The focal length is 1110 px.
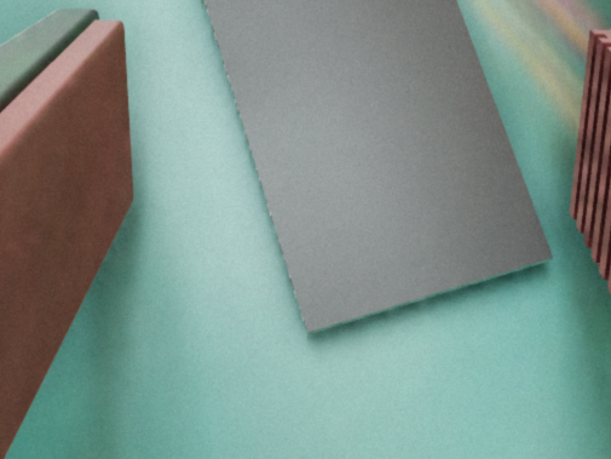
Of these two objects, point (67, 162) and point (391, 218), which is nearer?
point (67, 162)

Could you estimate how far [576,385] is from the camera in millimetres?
132

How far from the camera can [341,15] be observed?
14.3cm

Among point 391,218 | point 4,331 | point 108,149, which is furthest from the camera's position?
point 391,218

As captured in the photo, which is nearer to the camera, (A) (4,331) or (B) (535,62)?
(A) (4,331)

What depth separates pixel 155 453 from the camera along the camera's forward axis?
5.16 inches

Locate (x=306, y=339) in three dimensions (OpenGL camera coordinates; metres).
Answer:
(0.000, -0.013, -0.135)

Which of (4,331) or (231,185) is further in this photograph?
(231,185)

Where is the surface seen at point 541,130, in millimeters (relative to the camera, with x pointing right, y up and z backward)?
(30, 13, -142)

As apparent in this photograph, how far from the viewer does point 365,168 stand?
137 mm

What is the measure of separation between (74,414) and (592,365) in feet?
0.205

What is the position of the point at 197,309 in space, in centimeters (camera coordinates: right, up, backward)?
(-1.3, -1.0, -13.6)

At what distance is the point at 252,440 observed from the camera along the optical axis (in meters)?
0.131

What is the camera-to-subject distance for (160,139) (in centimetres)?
14.2

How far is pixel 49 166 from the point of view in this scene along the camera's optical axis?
91 millimetres

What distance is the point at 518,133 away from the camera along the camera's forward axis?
14.1cm

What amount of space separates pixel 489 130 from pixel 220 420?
0.049 m

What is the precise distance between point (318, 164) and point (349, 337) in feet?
0.071

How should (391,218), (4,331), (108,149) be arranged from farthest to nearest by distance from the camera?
(391,218) > (108,149) > (4,331)

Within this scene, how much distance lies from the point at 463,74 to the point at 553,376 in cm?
3.9

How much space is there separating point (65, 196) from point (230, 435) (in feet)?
0.149

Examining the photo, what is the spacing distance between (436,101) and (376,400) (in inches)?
1.49

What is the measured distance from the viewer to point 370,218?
135mm
